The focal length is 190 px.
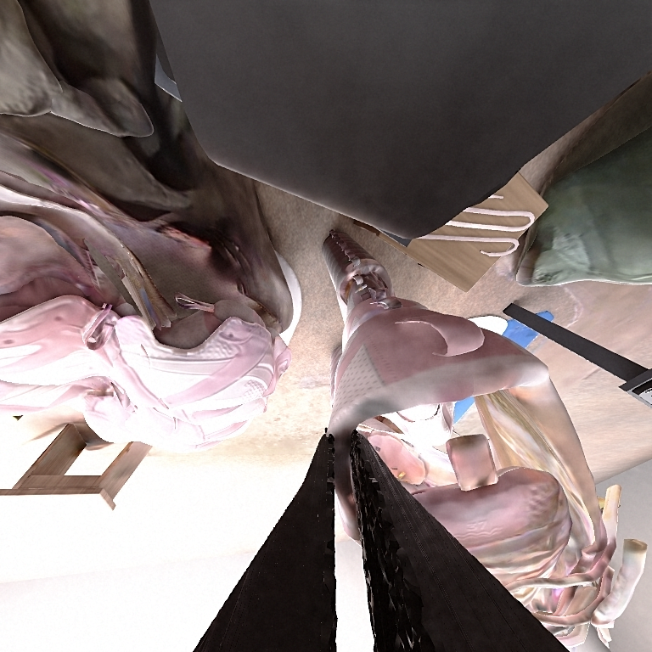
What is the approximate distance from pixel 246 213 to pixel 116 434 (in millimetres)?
377

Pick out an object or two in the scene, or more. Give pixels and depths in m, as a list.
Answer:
- wooden stool [81, 491]: 0.668 m
- whitish cord [469, 209]: 0.327 m

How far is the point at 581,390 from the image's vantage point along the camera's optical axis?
1099 millimetres

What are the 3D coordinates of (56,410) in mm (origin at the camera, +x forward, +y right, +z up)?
(764, -1058, -331)

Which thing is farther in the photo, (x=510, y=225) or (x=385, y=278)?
(x=510, y=225)

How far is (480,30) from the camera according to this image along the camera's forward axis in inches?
0.99

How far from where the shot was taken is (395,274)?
593mm

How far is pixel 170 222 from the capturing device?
8.97 inches

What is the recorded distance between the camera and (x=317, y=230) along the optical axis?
506 millimetres

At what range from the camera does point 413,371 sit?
0.065 m

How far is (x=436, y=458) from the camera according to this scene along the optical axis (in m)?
0.323

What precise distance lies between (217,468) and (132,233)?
56.09 inches

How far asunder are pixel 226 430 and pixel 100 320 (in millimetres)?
150

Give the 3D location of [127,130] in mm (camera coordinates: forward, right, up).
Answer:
(176, -179, 177)

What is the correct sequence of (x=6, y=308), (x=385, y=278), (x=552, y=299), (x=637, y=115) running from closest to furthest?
(x=6, y=308) → (x=385, y=278) → (x=637, y=115) → (x=552, y=299)

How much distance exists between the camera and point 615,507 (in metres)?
0.075

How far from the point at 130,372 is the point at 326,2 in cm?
19.7
